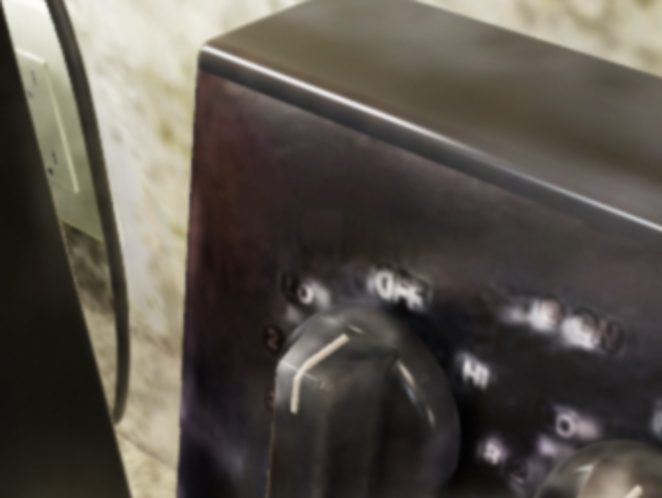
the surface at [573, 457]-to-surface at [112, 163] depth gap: 29 cm
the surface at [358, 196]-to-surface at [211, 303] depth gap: 4 cm
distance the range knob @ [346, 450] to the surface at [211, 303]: 7 cm
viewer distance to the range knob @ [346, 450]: 27 cm
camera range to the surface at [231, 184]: 30 cm
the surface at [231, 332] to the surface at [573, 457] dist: 10 cm
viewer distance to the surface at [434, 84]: 28 cm
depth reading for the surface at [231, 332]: 32 cm
